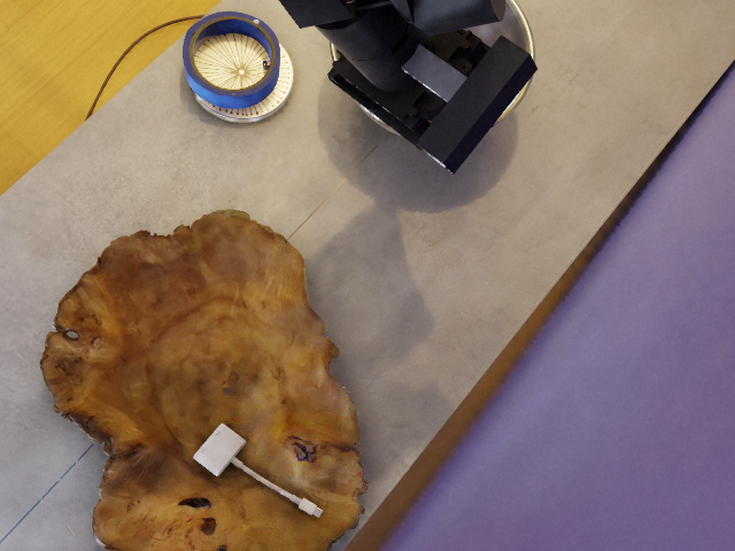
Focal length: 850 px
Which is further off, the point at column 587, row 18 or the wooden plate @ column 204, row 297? The point at column 587, row 18
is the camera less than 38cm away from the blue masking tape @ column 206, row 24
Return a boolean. False
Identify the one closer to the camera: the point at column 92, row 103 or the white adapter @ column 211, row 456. The white adapter @ column 211, row 456
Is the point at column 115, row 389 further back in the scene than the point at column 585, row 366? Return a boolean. True
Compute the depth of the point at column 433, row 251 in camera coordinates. Roughly 82.0cm
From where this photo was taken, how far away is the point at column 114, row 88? Roughly 165.8cm
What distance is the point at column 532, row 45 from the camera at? Roughly 81.4cm
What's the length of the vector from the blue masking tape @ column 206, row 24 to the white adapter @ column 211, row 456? Roughly 41.1cm
